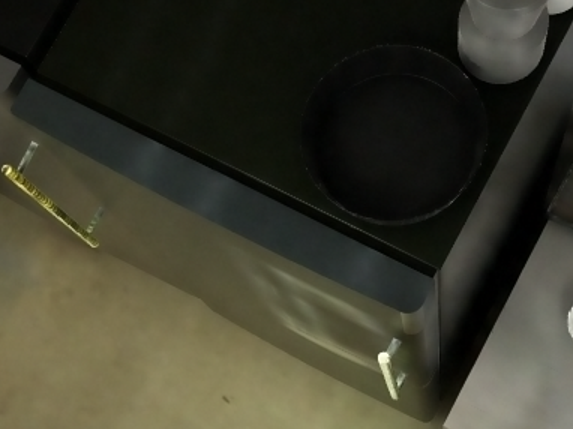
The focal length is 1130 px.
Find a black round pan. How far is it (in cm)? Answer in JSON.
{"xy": [404, 138], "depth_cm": 175.6}
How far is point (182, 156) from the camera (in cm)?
180.1
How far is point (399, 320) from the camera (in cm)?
177.2
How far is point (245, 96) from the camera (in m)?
1.814
